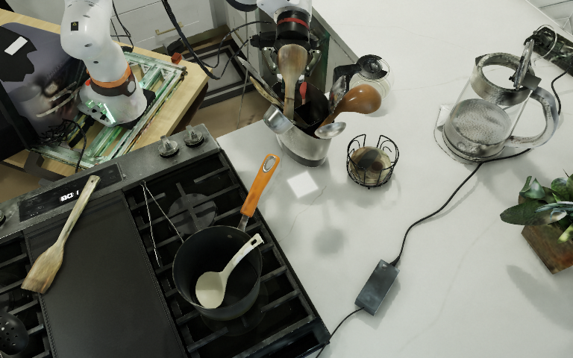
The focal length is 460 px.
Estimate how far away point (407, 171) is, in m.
1.175
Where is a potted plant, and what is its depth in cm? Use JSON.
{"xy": [538, 215], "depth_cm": 92.0}
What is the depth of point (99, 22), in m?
1.166
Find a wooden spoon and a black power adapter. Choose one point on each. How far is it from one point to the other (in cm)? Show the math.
Wooden spoon: at (295, 60), depth: about 93.9 cm
Black power adapter: at (376, 281), depth: about 98.4 cm
Difference across the image: about 48.8 cm
Depth difference = 98.4 - 93.9 = 4.5 cm
Distance = sqrt(difference across the image^2 + depth difference^2) = sqrt(48.8^2 + 4.5^2) = 49.0 cm
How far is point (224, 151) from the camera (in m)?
1.214
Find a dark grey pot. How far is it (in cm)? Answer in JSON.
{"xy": [212, 247], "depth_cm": 98.8}
